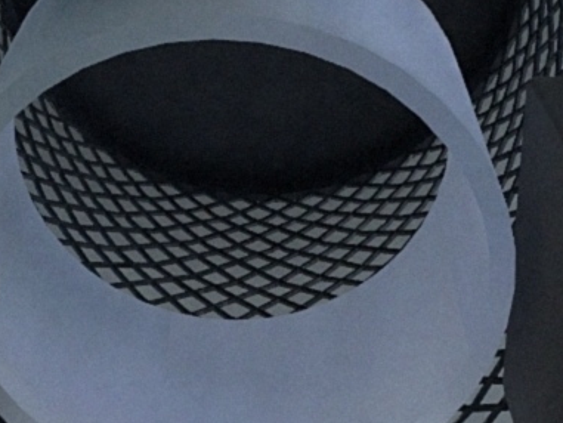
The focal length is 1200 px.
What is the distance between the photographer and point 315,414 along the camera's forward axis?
0.273 feet

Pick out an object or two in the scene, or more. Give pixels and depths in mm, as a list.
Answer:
- white empty core (234, 386): 87 mm

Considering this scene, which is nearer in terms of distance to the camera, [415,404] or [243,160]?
[415,404]

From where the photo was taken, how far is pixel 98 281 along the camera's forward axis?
92 millimetres

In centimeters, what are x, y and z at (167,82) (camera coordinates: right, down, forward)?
(-1.6, -1.9, 17.1)

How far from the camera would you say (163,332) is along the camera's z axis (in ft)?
0.299

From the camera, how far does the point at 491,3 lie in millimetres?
167

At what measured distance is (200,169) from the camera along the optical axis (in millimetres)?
177

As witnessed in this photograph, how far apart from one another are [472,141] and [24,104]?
2.5 centimetres

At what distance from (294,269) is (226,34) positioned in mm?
96

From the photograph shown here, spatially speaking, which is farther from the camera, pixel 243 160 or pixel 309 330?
pixel 243 160

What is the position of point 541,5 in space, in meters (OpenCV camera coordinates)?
(0.034, -0.027, 0.156)

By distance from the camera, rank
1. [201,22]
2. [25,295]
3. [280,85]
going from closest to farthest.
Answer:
1. [201,22]
2. [25,295]
3. [280,85]

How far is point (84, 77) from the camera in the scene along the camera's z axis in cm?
17.1

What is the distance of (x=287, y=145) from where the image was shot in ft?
0.577

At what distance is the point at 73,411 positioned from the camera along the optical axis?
0.079 meters

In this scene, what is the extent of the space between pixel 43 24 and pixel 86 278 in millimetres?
26
